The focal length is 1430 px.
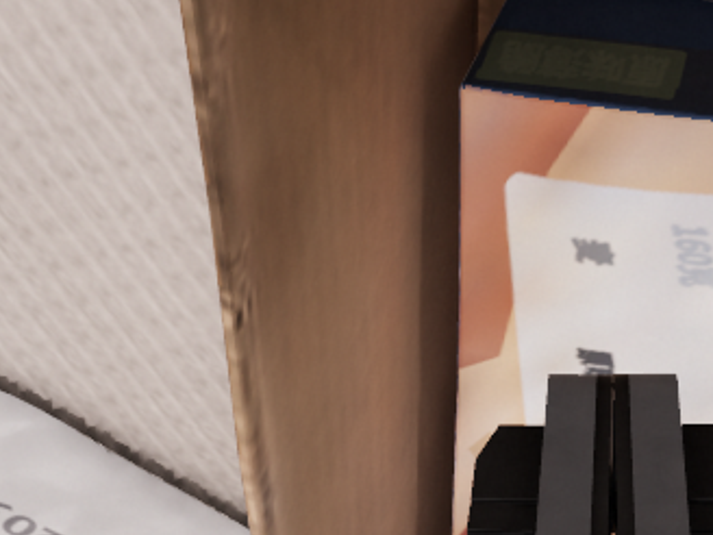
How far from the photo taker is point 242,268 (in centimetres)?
19.3

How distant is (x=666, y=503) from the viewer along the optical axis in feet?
0.424

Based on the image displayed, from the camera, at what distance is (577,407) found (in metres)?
0.141

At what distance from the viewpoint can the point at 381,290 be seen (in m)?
0.262

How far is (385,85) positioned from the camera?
23.7cm

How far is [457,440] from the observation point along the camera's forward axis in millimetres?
303
